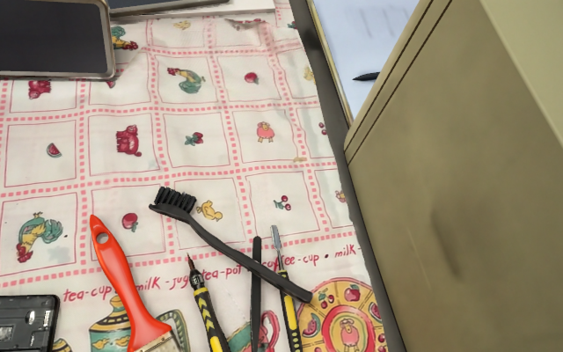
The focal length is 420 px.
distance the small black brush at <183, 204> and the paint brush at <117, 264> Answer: Best guess: 8 centimetres.
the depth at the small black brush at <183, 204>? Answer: Somewhere near 41 centimetres.
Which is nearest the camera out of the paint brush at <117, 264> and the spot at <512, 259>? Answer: The nearer one is the spot at <512, 259>.
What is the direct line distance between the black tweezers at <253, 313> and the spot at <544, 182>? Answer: That's roughly 26 centimetres.
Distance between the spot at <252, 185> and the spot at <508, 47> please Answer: It's about 28 centimetres.
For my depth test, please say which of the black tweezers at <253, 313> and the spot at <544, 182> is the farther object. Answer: the black tweezers at <253, 313>
